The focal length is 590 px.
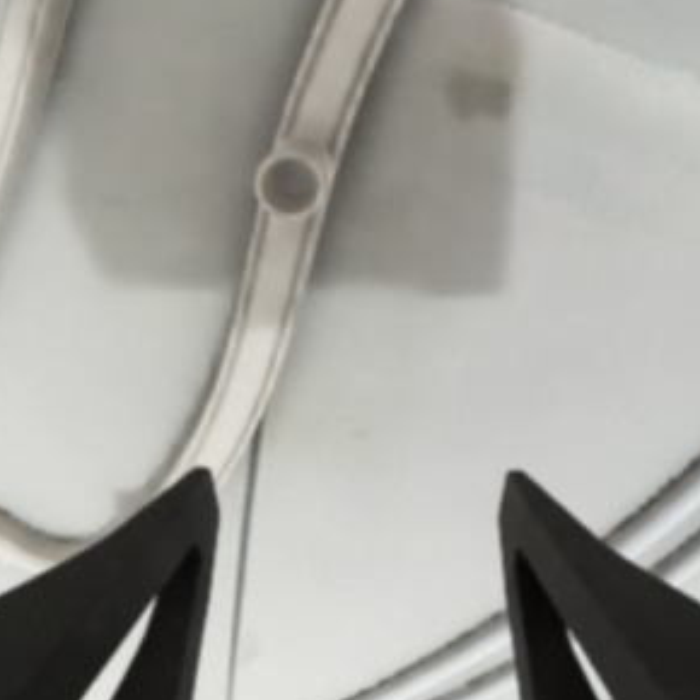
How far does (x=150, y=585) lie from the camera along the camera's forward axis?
0.258 feet

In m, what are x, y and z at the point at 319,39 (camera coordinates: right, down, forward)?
(-0.007, -0.063, 0.109)

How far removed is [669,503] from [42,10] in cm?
23.3

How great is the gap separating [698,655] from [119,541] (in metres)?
0.07

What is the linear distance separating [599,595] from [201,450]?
0.12 metres

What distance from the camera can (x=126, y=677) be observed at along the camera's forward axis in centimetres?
8.7

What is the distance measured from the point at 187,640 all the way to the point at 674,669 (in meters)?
0.08

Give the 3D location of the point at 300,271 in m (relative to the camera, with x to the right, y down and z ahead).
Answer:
(-0.011, -0.018, 0.136)

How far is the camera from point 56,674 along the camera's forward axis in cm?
5.2

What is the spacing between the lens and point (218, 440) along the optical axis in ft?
0.54

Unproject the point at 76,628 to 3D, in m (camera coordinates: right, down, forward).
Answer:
(-0.030, 0.032, 0.057)

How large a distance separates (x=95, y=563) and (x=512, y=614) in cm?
7.1

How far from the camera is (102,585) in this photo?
0.218 ft

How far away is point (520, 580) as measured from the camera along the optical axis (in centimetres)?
9.7

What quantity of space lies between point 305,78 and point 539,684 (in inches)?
4.85

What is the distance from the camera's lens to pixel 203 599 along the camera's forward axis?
0.335 feet

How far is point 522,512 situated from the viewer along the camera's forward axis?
0.10m

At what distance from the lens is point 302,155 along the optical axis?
108 mm
